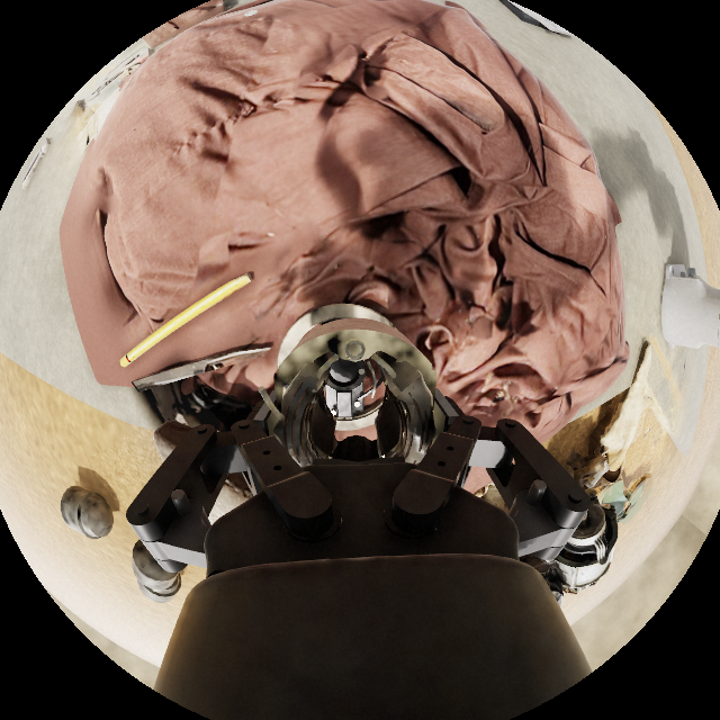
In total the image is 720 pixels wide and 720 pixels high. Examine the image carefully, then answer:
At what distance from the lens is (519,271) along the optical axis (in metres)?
0.202

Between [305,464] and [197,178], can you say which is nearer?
[305,464]

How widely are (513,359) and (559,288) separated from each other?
89 millimetres

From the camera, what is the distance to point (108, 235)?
0.547ft

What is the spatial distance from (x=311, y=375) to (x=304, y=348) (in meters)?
0.014

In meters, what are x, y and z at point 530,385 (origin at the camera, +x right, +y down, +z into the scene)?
(0.173, 0.026, 0.234)

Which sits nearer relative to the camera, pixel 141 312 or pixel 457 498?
pixel 457 498

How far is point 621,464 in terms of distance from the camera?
1.047ft

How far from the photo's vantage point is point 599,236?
198 mm

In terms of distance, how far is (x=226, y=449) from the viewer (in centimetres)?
9.5

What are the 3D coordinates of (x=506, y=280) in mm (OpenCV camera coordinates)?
(132, -71, 209)

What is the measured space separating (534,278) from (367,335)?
0.628 ft

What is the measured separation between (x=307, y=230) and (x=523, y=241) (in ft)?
0.627

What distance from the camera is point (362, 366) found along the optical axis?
0.222 meters

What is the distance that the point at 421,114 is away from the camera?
5.97 inches

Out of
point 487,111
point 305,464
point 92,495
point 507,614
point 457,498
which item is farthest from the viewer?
point 92,495

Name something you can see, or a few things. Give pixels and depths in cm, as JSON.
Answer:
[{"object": "yellow rod", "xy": [189, 312], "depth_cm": 19.3}, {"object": "motor stator", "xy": [313, 358], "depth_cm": 12.1}]

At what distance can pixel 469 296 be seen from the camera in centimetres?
21.5
